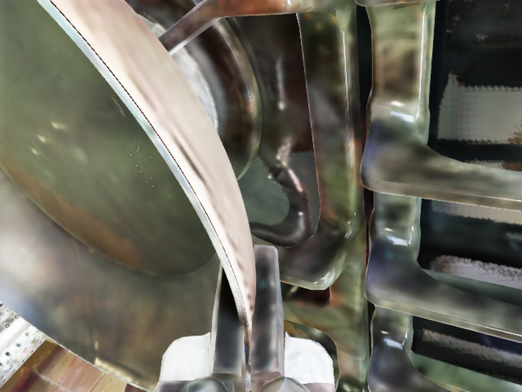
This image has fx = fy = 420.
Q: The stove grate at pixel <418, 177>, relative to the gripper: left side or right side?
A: Right.
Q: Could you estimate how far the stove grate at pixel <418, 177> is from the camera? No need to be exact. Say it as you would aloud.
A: Eleven centimetres.
